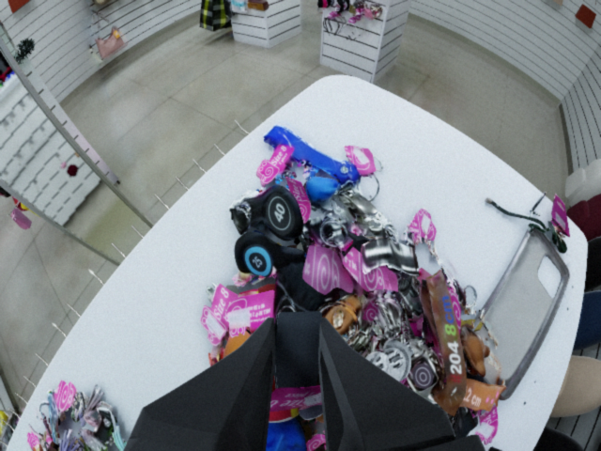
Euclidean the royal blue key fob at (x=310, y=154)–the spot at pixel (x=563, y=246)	32.3 centimetres.
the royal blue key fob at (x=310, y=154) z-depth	26.0 centimetres.
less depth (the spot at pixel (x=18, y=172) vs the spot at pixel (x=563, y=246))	The spot at pixel (x=563, y=246).
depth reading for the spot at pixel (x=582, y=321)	69.6 centimetres.
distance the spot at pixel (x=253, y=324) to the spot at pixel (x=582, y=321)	153.5 centimetres.
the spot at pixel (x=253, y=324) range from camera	16.8 centimetres.
